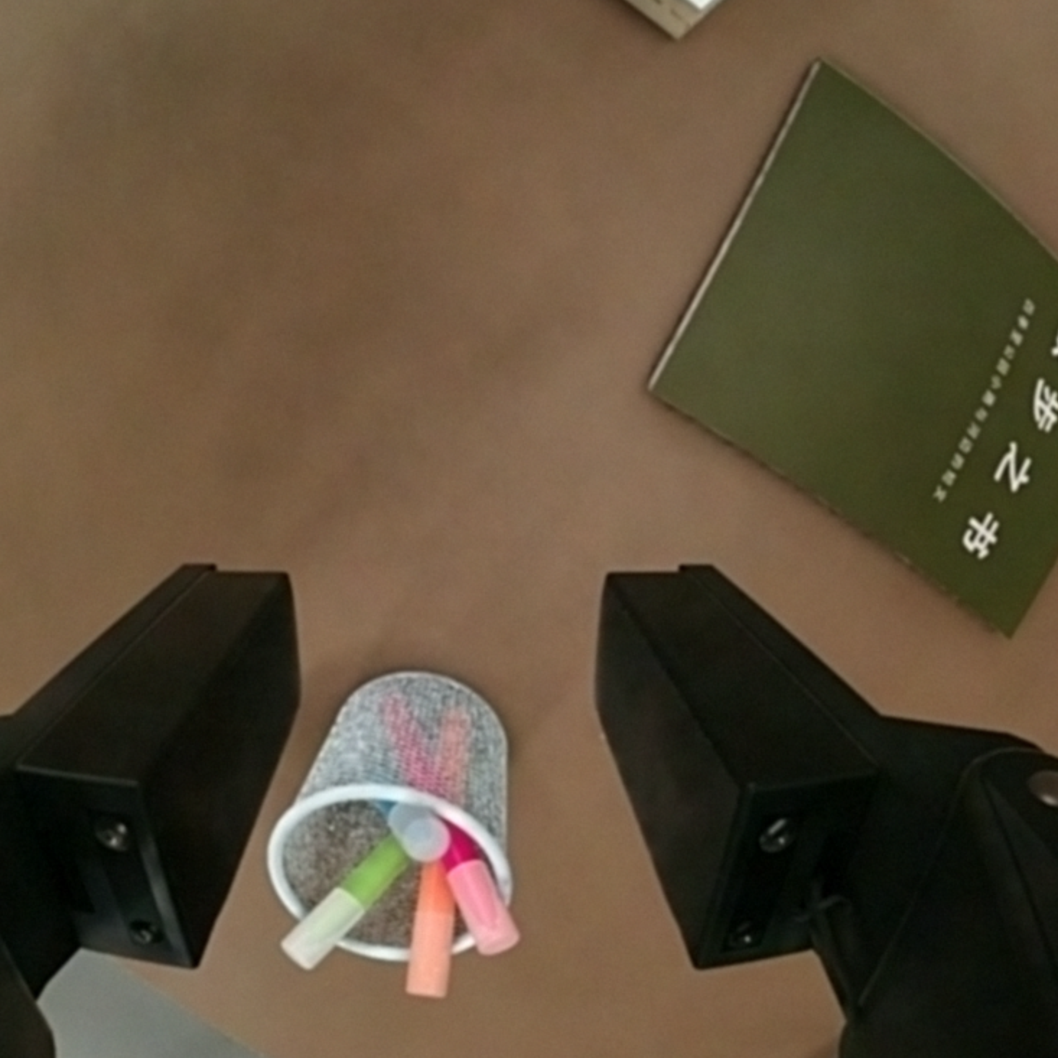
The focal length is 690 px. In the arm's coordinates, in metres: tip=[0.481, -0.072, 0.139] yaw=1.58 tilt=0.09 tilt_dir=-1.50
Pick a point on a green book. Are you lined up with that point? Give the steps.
Green book: at (898, 334)
Where the gripper would land: (492, 439)
Gap right in the picture ≈ 0.175 m
Gap up in the picture ≈ 0.055 m
Picture right, in the arm's axes = (cos(yaw), sin(yaw)) = (cos(1.58), sin(1.58)) = (-0.009, 1.000)
Picture up, in the arm's axes = (-sin(yaw), cos(yaw)) = (-1.000, -0.009)
Move = gap right * picture right + gap up * picture up = 0.175 * (-0.009, 1.000) + 0.055 * (-1.000, -0.009) = (-0.057, 0.175) m
New position = tip + move = (0.481, -0.072) + (-0.057, 0.175) = (0.424, 0.103) m
Length of the move = sqrt((-0.057)^2 + 0.175^2) = 0.184 m
Lined up (within 0.02 m)? 0.184 >= 0.02, so no
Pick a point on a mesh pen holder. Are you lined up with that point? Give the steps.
Mesh pen holder: at (339, 735)
Where the gripper would land: (492, 439)
Gap right in the picture ≈ -0.058 m
Gap up in the picture ≈ -0.115 m
Picture right, in the arm's axes = (cos(yaw), sin(yaw)) = (cos(1.58), sin(1.58)) = (-0.009, 1.000)
Picture up, in the arm's axes = (-sin(yaw), cos(yaw)) = (-1.000, -0.009)
Move = gap right * picture right + gap up * picture up = -0.058 * (-0.009, 1.000) + (-0.115) * (-1.000, -0.009) = (0.116, -0.057) m
New position = tip + move = (0.481, -0.072) + (0.116, -0.057) = (0.597, -0.129) m
Length of the move = sqrt(0.116^2 + (-0.057)^2) = 0.129 m
Lined up (within 0.02 m)? 0.129 >= 0.02, so no
